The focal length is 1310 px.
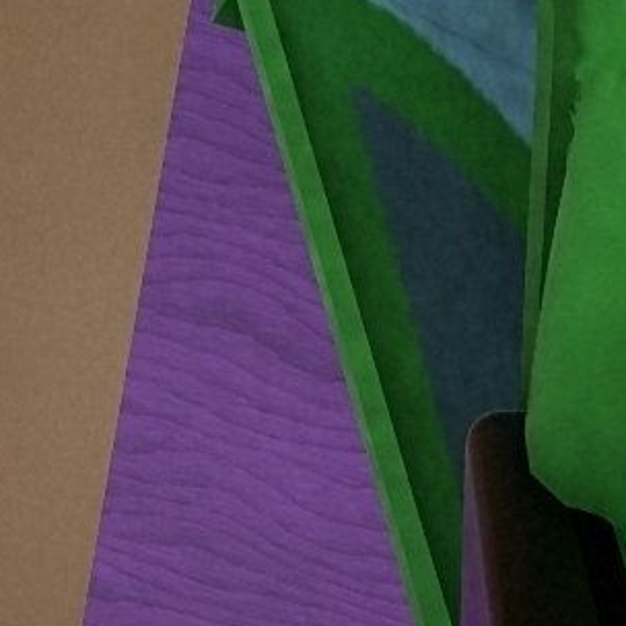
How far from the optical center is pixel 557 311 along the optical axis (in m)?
0.067

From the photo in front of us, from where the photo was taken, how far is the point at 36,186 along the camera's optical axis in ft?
1.229

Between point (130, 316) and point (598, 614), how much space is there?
32.5 centimetres

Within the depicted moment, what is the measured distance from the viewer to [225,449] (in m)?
0.261

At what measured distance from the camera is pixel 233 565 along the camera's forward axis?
266 millimetres

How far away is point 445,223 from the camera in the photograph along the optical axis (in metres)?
0.145

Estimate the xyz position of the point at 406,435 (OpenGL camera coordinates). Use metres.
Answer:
(0.009, -0.012, -0.129)

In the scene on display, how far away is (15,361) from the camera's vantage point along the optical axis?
38.6 cm

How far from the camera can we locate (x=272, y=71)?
133 mm

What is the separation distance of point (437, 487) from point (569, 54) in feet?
0.213

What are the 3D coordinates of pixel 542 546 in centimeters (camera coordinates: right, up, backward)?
(1.1, -1.1, -6.3)

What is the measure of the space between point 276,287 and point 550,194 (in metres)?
0.177

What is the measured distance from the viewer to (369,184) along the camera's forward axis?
13.7 cm

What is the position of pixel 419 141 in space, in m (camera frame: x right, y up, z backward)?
(0.012, 0.019, -0.146)

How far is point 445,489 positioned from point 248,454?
13.3 cm

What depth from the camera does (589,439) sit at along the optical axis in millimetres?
65
